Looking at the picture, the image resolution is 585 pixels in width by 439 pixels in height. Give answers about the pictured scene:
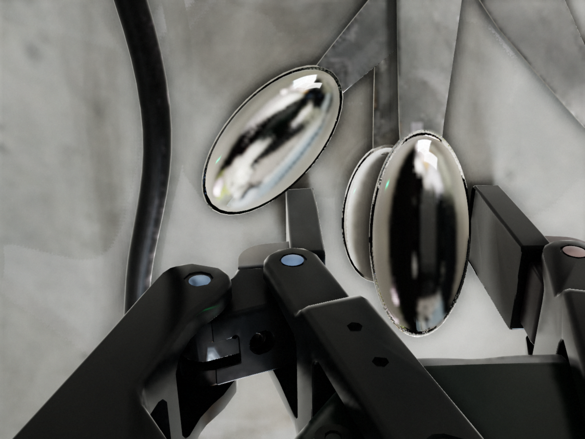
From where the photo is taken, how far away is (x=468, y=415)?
0.088 meters

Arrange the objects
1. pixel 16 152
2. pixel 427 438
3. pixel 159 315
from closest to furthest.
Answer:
pixel 427 438 < pixel 159 315 < pixel 16 152

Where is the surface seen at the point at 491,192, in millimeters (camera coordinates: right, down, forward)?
(51, -7, 160)

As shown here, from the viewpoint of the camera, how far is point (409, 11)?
0.141m

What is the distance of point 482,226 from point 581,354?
0.238 feet

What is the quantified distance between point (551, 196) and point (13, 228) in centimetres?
14.6

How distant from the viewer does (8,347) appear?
182 mm

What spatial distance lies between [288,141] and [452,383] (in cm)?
8.2

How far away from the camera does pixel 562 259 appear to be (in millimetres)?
122

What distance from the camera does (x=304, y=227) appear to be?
0.142 metres

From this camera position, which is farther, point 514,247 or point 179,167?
point 179,167

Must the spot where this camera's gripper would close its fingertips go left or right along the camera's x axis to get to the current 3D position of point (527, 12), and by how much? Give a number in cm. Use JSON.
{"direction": "right", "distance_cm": 3.0}

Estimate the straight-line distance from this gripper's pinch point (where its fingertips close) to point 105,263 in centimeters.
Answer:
7.9

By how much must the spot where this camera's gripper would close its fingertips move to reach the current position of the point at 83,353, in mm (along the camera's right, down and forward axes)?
(-88, 40, 12)

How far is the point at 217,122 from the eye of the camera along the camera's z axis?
15.8cm

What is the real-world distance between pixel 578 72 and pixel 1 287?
163mm

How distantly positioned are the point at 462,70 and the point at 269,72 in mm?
48

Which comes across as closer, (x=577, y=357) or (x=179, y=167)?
(x=577, y=357)

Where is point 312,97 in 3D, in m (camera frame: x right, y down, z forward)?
(0.005, -0.030, 0.154)

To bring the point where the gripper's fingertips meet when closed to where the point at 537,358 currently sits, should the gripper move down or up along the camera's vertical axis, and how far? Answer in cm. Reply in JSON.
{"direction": "down", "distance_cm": 2.3}

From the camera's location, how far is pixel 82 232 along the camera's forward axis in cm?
16.8

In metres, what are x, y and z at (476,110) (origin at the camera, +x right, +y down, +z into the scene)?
(0.047, -0.028, 0.160)

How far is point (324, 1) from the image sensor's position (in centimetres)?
14.8

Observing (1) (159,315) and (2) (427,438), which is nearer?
(2) (427,438)

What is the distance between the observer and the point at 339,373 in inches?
3.44

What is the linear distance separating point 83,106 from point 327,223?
0.229 feet

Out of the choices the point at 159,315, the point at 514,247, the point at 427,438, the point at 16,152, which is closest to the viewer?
the point at 427,438
